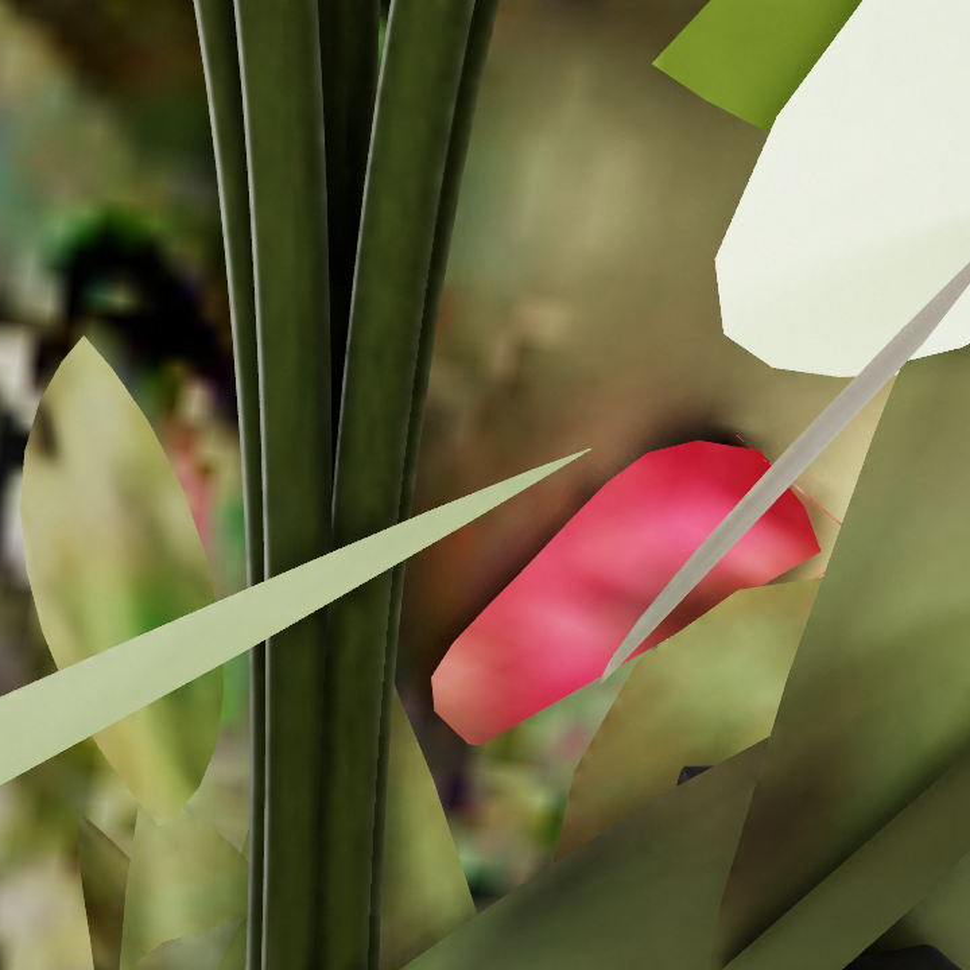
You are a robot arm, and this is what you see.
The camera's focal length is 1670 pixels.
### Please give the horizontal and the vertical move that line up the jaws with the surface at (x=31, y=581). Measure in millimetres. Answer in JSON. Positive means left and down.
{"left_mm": 22, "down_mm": -6}

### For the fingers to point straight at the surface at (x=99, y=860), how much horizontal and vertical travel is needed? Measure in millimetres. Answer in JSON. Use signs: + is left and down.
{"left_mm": 17, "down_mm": 16}

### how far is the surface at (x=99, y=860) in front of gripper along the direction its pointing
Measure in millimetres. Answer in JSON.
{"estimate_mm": 13}

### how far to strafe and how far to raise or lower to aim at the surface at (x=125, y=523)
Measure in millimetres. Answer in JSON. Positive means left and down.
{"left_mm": 13, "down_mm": -16}

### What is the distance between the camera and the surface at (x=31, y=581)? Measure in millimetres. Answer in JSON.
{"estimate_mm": 129}

